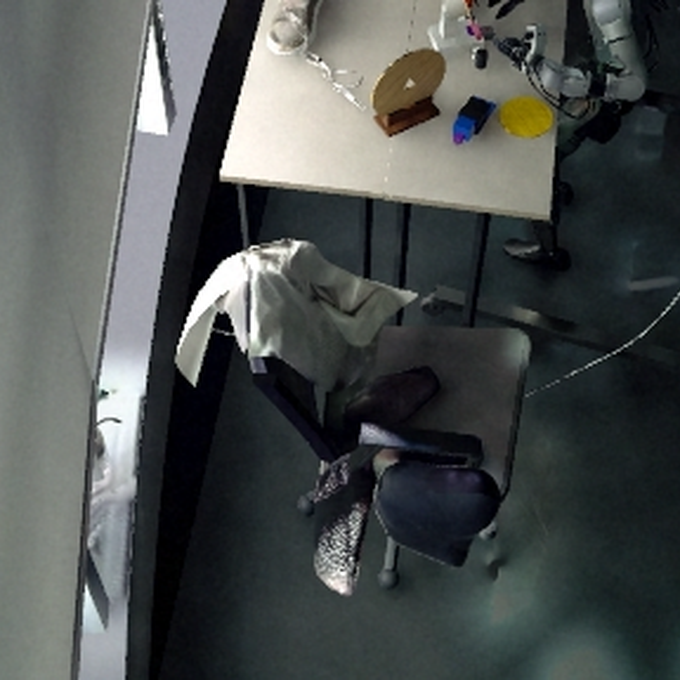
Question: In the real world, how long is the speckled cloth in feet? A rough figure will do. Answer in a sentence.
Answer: A ruler laid along the speckled cloth would read about 1 ft.

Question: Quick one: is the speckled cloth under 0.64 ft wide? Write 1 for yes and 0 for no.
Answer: 1

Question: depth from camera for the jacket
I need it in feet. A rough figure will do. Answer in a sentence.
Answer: The distance from the camera to the jacket is 10 ft.

